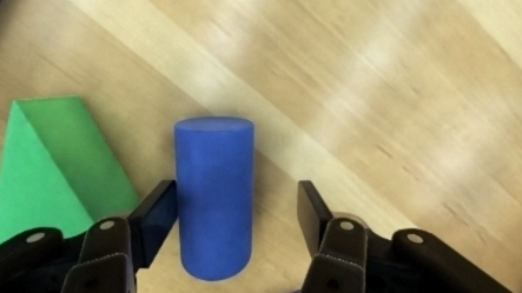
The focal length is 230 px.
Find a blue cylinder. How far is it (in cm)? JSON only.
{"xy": [206, 172], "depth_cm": 9.9}
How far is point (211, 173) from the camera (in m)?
0.099
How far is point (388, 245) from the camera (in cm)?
7.4
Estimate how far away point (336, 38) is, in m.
0.127
